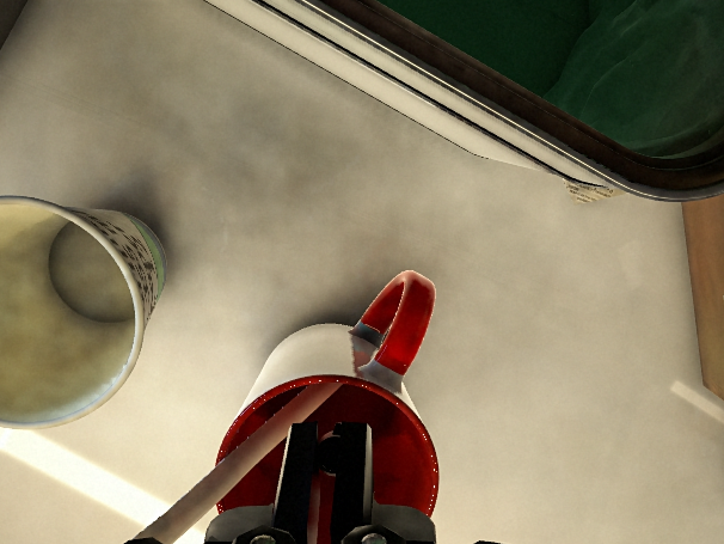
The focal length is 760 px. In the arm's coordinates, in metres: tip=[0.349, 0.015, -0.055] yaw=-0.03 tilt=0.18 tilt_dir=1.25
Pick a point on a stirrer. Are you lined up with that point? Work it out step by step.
Stirrer: at (218, 482)
Where the gripper would land: (335, 453)
Offset right in the image ≈ -0.044 m
Offset up in the image ≈ -0.055 m
Image right, in the arm's axes = (cos(yaw), sin(yaw)) = (cos(-0.03), sin(-0.03)) = (1.000, -0.030)
Image up, in the arm's axes = (-sin(yaw), cos(yaw)) = (0.030, 1.000)
Move = offset right · image right + offset up · image up = -0.044 · (1.000, -0.030) + (-0.055) · (0.030, 1.000) = (-0.046, -0.054) m
Goal = tip + move = (0.349, 0.015) + (-0.046, -0.054) = (0.303, -0.039) m
Distance to move = √((-0.046)² + (-0.054)²) = 0.071 m
Lined up (within 0.02 m)? 0.071 ≥ 0.02, so no
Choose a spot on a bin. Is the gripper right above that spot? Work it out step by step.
Bin: at (386, 73)
Where the gripper would land: (335, 453)
Offset right in the image ≈ 0.016 m
Offset up in the image ≈ 0.092 m
Image right, in the arm's axes = (cos(yaw), sin(yaw)) = (cos(-0.03), sin(-0.03)) = (1.000, -0.030)
Image up, in the arm's axes = (-sin(yaw), cos(yaw)) = (0.030, 1.000)
Move = offset right · image right + offset up · image up = 0.016 · (1.000, -0.030) + 0.092 · (0.030, 1.000) = (0.019, 0.092) m
Goal = tip + move = (0.349, 0.015) + (0.019, 0.092) = (0.368, 0.107) m
Distance to move = √(0.019² + 0.092²) = 0.094 m
Lined up (within 0.02 m)? 0.094 ≥ 0.02, so no
